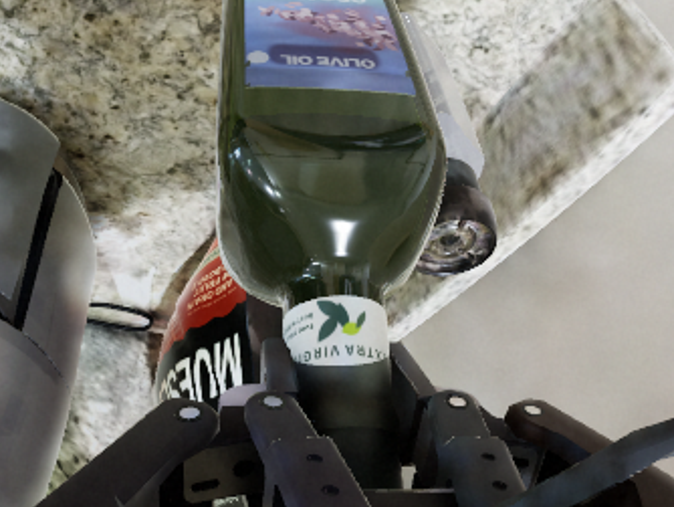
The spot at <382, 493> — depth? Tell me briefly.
Somewhere near 9.7 cm.
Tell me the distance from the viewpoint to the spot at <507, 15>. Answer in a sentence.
The depth is 36.6 cm.
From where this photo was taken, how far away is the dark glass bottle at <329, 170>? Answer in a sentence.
I'd estimate 15.9 cm.
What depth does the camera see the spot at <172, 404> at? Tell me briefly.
Looks like 11.4 cm.
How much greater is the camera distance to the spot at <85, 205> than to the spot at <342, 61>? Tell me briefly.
Close to 29.6 cm.
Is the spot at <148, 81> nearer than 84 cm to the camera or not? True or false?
True
